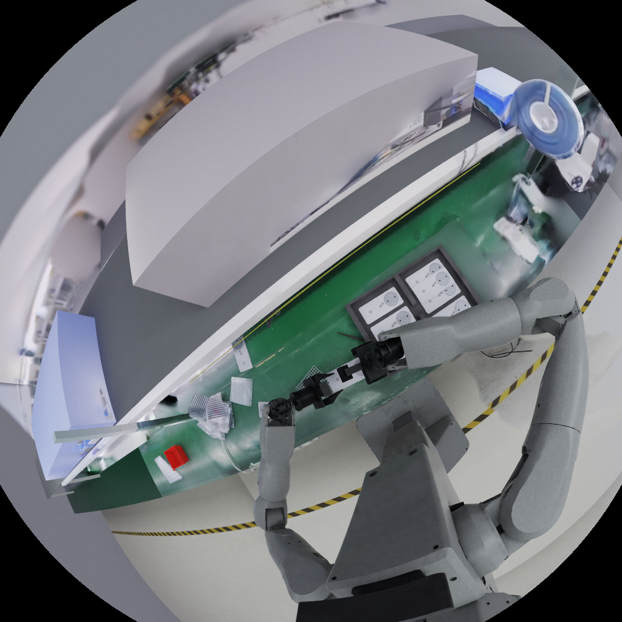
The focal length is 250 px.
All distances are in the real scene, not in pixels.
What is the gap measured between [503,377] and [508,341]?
1.257 metres

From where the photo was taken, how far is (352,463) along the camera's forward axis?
4.806 feet

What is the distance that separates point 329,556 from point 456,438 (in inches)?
61.96

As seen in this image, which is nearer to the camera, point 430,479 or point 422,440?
point 430,479

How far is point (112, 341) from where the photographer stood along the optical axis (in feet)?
2.405

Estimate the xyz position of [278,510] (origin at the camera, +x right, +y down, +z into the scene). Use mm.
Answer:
(-108, 665, 624)

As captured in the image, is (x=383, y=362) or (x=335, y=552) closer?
(x=383, y=362)

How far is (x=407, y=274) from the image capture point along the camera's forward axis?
0.868m

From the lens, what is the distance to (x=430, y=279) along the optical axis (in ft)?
2.720

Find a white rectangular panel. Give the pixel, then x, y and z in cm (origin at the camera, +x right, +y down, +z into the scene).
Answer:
[422, 292], at (40.7, -6.8, 83.2)

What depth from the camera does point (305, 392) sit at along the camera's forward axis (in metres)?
0.705

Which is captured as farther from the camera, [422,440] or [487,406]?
[487,406]

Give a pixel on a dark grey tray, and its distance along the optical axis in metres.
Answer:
(359,323), 0.872 metres

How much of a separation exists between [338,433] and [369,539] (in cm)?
136.9

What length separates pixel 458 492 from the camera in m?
1.168

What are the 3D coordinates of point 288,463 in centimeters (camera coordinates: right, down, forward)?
(-6.9, 46.1, 64.0)

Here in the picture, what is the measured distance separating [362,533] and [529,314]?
0.526 metres

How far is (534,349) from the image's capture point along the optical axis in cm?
118.2

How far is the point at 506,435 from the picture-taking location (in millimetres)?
1143
